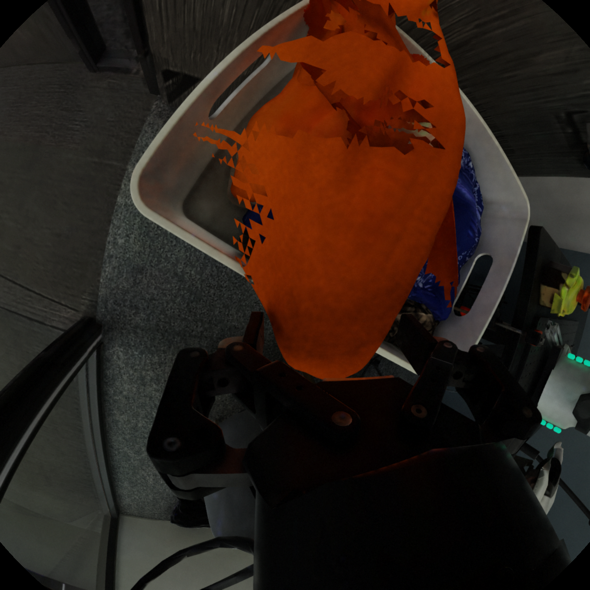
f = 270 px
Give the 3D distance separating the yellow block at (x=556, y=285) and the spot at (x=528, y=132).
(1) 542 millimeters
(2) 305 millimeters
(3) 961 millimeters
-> 2
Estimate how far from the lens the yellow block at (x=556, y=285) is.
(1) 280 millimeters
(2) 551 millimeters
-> 1
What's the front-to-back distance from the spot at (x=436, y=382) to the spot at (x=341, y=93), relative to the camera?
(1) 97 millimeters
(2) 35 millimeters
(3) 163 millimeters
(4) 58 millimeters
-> 2
